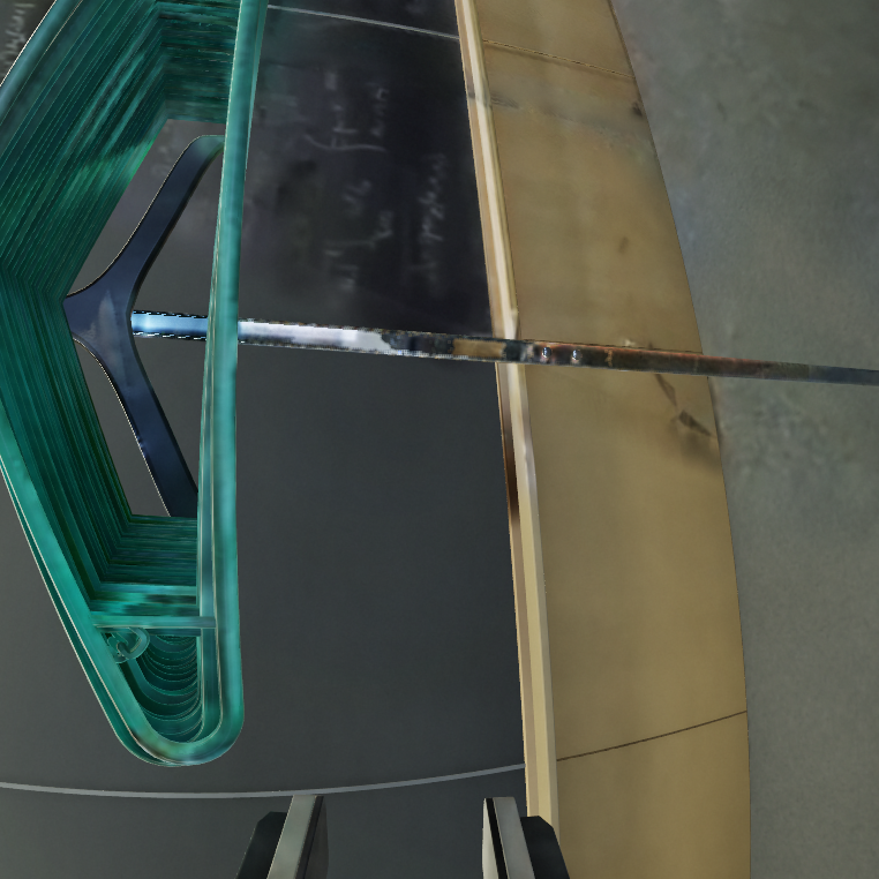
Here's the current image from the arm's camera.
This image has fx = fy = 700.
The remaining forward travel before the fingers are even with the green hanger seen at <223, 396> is 0.117 metres.
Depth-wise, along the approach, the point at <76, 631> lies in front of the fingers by 0.097 metres.
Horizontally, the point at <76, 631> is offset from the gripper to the left.
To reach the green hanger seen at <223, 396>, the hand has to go left.
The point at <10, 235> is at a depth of 0.297 metres.
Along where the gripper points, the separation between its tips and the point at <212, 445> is 0.117 metres.
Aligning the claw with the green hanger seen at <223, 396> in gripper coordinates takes 0.069 metres to the left and 0.089 metres up.
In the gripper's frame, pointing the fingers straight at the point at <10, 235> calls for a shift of 0.194 metres to the left and 0.161 metres up.
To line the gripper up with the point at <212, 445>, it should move 0.073 metres to the left and 0.071 metres up.
